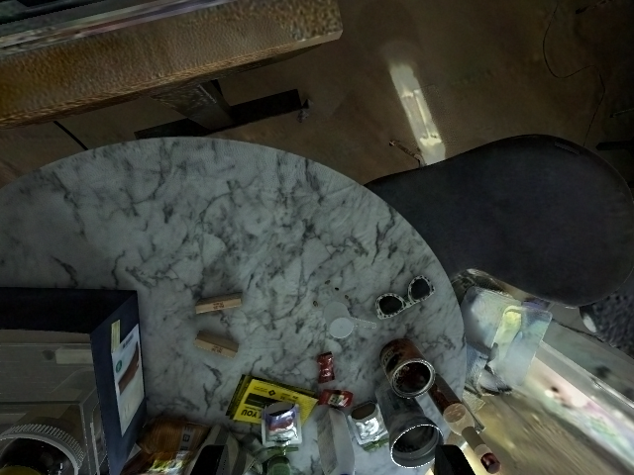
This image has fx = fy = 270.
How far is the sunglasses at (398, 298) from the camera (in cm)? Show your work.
Real span ≈ 11.6 cm
Endpoints: (376, 311), (430, 282)
Span in pixels = √((430 − 376)² + (311 − 282)²) = 61 px
Distance from the camera = focal length × real span / span in pixels = 270 × 11.6 / 61 = 51.3 cm
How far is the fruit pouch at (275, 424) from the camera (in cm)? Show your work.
Real span ≈ 7.8 cm
Endpoints: (261, 426), (300, 423)
Span in pixels = √((300 − 261)² + (426 − 423)²) = 39 px
Distance from the camera = focal length × real span / span in pixels = 270 × 7.8 / 39 = 54.0 cm
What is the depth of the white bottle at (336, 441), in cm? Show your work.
Real span ≈ 6.7 cm
Endpoints: (318, 443), (351, 440)
Span in pixels = √((351 − 318)² + (443 − 440)²) = 33 px
Distance from the camera = focal length × real span / span in pixels = 270 × 6.7 / 33 = 54.8 cm
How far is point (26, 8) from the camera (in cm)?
32.5
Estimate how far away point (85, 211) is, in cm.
40.2
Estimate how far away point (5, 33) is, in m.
0.328
